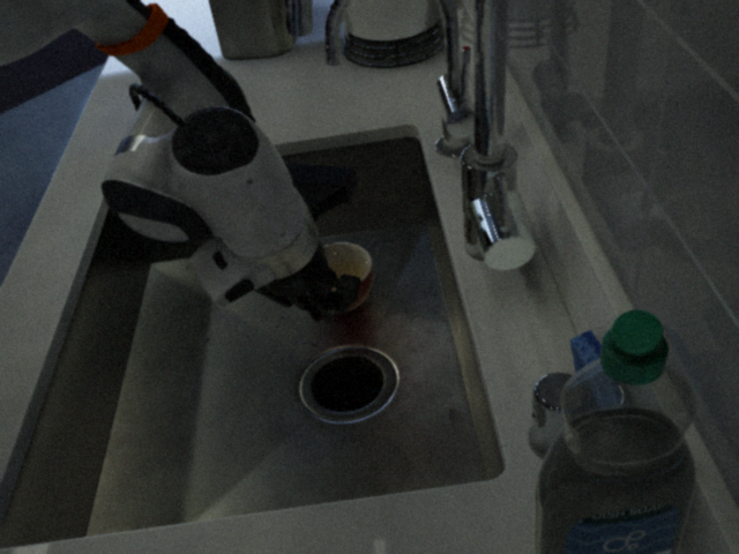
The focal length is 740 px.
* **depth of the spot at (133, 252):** 1.034 meters
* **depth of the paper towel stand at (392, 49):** 1.110 meters
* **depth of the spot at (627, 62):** 0.478 meters
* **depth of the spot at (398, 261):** 1.039 meters
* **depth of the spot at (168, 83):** 0.692 meters
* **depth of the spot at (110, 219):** 0.964 meters
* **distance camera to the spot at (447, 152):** 0.914 meters
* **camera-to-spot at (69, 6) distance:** 0.556 meters
